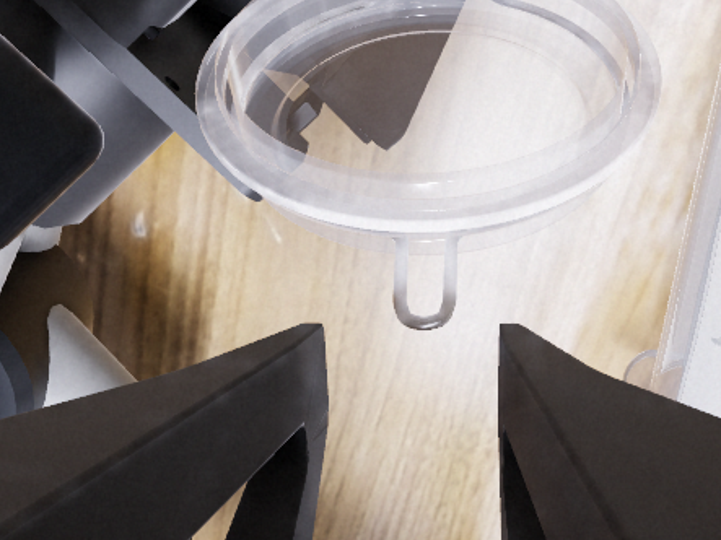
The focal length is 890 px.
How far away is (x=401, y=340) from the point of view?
0.305 meters

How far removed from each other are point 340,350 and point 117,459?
0.253 m

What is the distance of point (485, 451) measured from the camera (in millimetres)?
322

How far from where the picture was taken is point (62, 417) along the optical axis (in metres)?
0.067

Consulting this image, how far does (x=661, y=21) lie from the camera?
0.804ft

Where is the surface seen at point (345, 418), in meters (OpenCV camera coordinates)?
(-0.004, 0.051, 0.322)

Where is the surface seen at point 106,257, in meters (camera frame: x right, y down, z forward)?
(-0.080, -0.005, 0.303)

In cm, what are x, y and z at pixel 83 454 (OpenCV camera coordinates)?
(-1.6, 1.1, 5.7)

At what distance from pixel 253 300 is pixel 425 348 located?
0.059 metres

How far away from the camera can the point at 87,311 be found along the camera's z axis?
265 millimetres

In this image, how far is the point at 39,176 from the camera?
0.388ft

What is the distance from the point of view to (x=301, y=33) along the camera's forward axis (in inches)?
6.78

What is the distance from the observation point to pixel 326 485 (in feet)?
1.104

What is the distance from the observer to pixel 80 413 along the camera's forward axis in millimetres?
68
